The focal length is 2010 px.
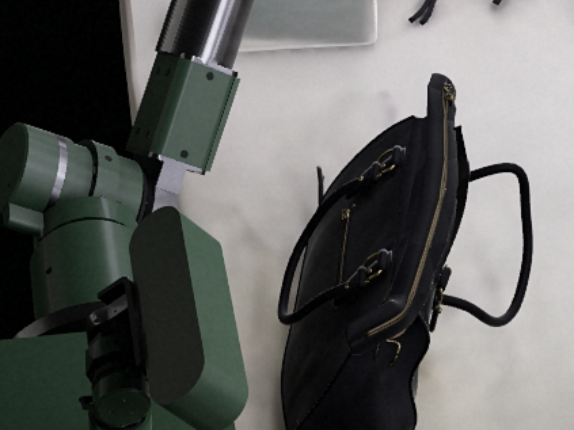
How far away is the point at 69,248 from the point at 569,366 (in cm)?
64.6

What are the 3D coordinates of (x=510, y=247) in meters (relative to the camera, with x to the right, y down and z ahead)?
(0.236, 0.034, 2.116)

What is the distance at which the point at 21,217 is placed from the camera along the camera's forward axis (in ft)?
5.196

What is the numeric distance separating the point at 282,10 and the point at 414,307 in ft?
2.066

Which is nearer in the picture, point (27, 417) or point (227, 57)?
point (27, 417)

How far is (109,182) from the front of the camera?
161.7 cm

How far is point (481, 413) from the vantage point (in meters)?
1.950

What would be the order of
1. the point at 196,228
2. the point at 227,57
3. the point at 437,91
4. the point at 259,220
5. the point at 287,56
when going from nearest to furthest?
the point at 196,228 → the point at 227,57 → the point at 437,91 → the point at 259,220 → the point at 287,56

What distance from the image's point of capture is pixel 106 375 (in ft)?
4.006

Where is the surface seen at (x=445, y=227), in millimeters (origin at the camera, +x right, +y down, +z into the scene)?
(147, 11, 1857)

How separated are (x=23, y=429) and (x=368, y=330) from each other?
459mm

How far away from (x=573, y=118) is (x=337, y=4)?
0.302 m

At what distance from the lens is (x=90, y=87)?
3417 mm

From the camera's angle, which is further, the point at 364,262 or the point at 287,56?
the point at 287,56

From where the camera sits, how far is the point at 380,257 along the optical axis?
5.987 ft

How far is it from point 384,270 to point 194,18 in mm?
314

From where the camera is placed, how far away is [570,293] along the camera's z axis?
2069mm

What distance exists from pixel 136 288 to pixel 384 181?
726mm

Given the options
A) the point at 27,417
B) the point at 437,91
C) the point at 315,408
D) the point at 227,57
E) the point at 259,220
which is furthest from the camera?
the point at 259,220

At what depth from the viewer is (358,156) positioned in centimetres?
203.6

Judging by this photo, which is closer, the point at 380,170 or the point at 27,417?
the point at 27,417

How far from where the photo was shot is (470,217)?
2147mm

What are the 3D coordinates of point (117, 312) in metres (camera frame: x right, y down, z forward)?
(-0.105, 0.060, 1.249)
